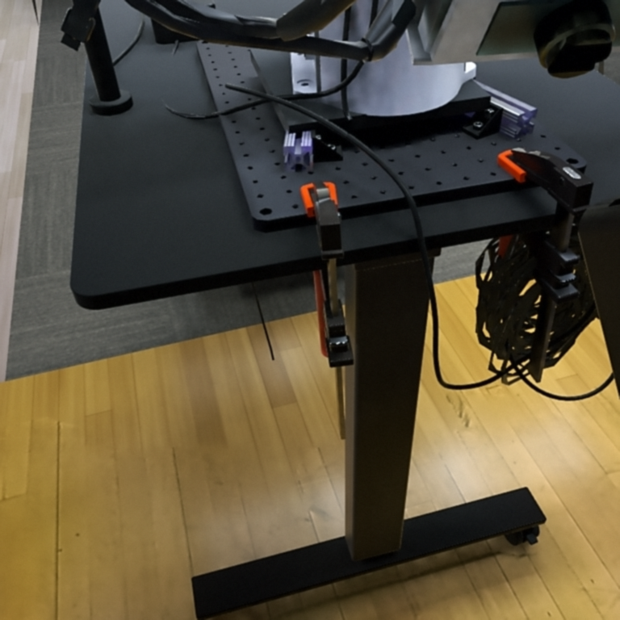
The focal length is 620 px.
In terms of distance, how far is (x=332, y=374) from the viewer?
144.3 centimetres

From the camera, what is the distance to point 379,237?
0.50m

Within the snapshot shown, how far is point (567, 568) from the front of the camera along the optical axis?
42.80 inches

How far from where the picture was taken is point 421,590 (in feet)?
3.51

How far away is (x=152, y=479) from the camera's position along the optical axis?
125.3 cm

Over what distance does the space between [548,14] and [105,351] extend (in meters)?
1.48

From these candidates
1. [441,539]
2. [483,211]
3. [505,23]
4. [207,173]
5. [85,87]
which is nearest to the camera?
[505,23]

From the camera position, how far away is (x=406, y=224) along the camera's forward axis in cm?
51.4

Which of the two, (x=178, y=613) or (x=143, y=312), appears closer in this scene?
(x=178, y=613)

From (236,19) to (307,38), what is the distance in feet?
0.06

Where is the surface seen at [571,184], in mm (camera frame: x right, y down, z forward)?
(198, -95, 473)

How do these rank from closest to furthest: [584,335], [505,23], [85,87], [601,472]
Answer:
[505,23] → [85,87] → [601,472] → [584,335]

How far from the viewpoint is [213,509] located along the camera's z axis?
1.20m

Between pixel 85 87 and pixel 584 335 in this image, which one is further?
pixel 584 335

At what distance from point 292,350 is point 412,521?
552 millimetres

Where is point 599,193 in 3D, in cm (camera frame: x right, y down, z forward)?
(25.0, -10.1, 53.9)

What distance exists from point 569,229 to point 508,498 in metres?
0.73

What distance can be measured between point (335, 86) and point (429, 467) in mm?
890

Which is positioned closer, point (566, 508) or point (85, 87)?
point (85, 87)

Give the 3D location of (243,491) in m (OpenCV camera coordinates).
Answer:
(-0.131, 0.356, 1.225)

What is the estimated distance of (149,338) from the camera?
1.55 meters

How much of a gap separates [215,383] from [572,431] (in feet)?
2.56

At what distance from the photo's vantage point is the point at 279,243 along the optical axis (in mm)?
502
